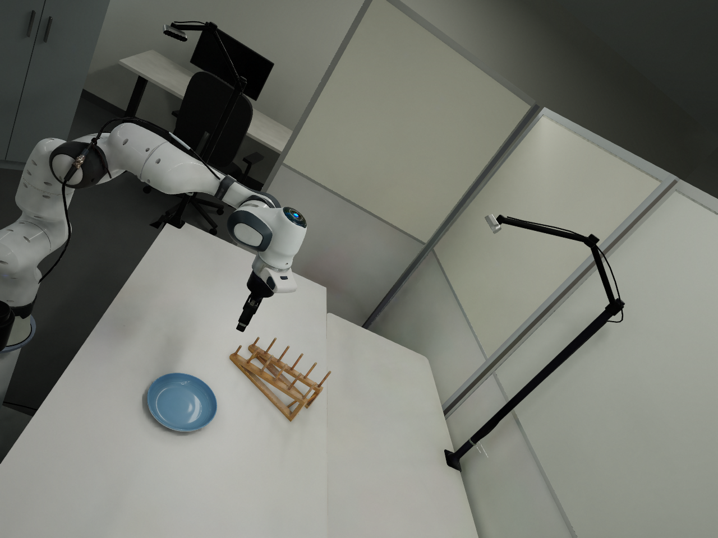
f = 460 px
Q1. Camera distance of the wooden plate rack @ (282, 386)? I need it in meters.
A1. About 1.50 m.

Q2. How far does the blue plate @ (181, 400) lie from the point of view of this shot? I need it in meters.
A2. About 1.33 m.

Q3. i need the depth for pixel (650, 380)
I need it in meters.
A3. About 1.34 m.

